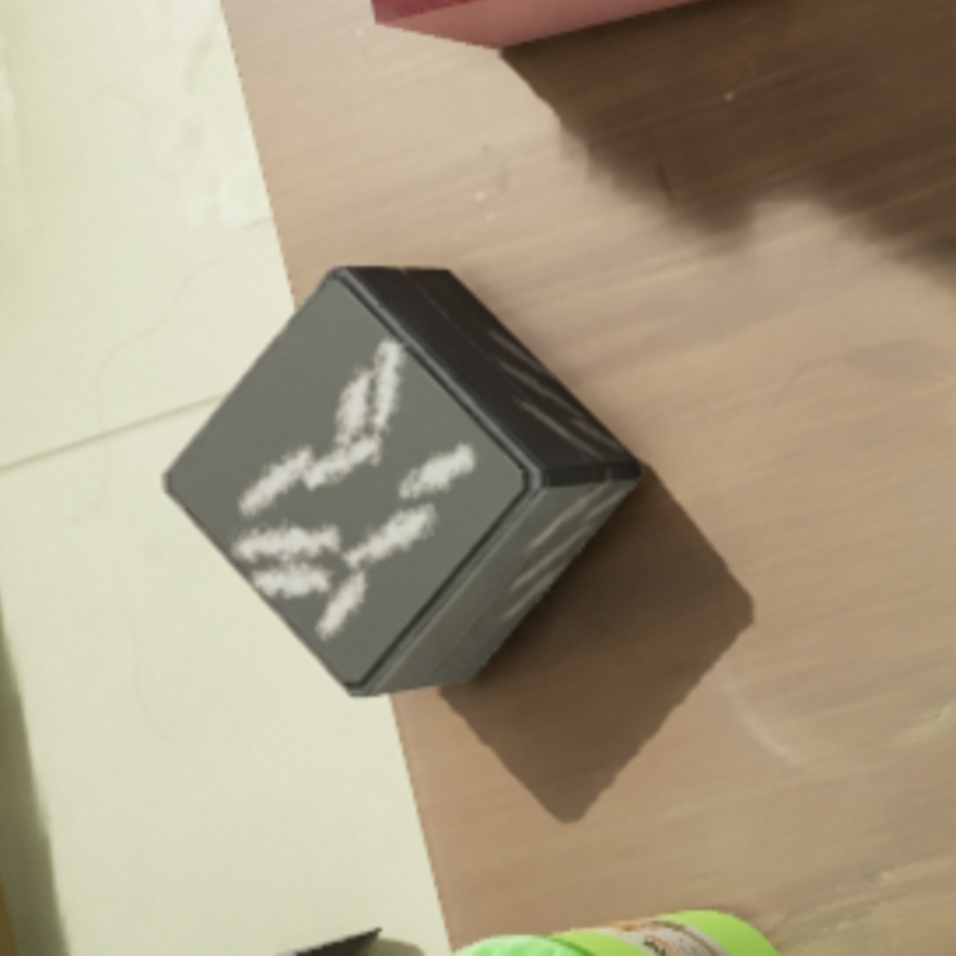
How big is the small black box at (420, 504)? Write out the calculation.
Real span ≈ 12.4 cm
Opposite edges: (262, 347), (528, 612)
Span in the image = √((528 − 262)² + (612 − 347)²) = 375 px
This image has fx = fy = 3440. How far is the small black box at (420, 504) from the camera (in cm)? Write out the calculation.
Distance = focal length × real span / span in the image = 3440 × 12.4 / 375 = 113.7 cm
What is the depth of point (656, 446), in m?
1.13
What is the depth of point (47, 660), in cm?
209.7
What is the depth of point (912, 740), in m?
1.09
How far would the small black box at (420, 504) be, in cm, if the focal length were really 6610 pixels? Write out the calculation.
Distance = focal length × real span / span in the image = 6610 × 12.4 / 375 = 218.6 cm
